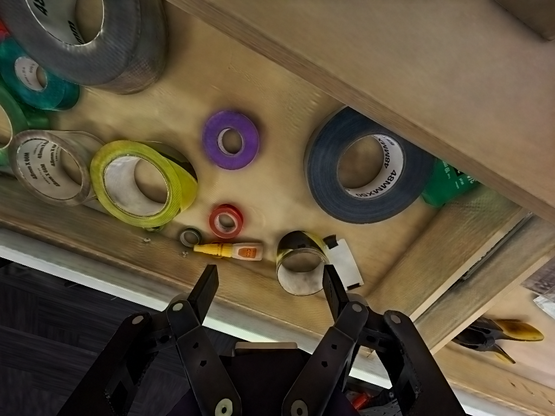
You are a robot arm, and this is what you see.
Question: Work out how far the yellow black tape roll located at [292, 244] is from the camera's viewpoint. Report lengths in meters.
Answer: About 0.277 metres.

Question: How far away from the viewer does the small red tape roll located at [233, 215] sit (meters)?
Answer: About 0.281 metres.

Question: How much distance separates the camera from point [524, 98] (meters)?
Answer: About 0.108 metres.

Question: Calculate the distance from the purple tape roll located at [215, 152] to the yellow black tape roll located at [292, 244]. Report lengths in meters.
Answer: About 0.169 metres.

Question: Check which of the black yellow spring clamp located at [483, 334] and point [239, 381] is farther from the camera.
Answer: The black yellow spring clamp located at [483, 334].

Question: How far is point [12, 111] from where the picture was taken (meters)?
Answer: About 0.229 metres.

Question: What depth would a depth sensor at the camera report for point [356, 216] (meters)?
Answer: About 0.250 metres.

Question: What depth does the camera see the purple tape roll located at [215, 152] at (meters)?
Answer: About 0.249 metres.

